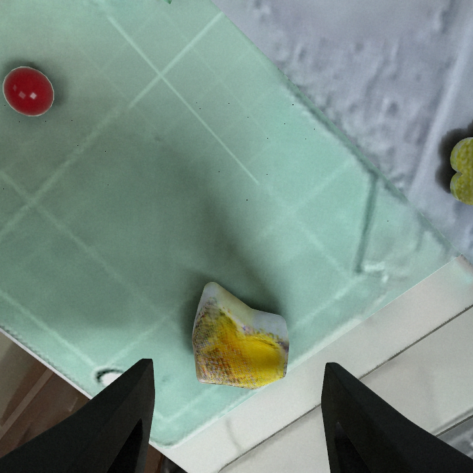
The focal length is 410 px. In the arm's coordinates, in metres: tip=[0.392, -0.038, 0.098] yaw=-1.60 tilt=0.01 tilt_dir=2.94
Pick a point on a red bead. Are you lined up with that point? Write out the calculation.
Red bead: at (24, 100)
Going straight down, the gripper lands at: (238, 359)
Offset right in the image ≈ -0.049 m
Offset up in the image ≈ 0.069 m
Image right, in the arm's axes = (cos(yaw), sin(yaw)) = (cos(-1.60), sin(-1.60)) = (-0.029, -1.000)
Image up, in the arm's axes = (-sin(yaw), cos(yaw)) = (1.000, -0.029)
Move = offset right · image right + offset up · image up = -0.049 · (-0.029, -1.000) + 0.069 · (1.000, -0.029) = (0.070, 0.047) m
New position = tip + move = (0.392, -0.038) + (0.070, 0.047) = (0.462, 0.009) m
Length of the move = √(0.070² + 0.047²) = 0.084 m
Lined up (within 0.02 m)? 0.084 ≥ 0.02, so no
